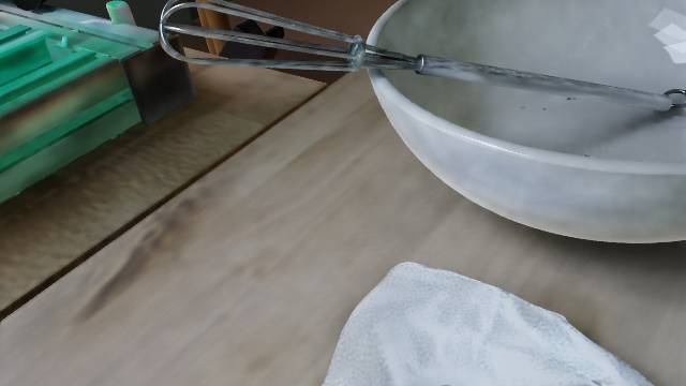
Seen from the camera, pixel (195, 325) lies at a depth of 178 millimetres.
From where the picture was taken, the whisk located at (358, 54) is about 167 millimetres away.
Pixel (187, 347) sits 171 millimetres from the camera.
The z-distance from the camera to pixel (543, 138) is 215 millimetres.
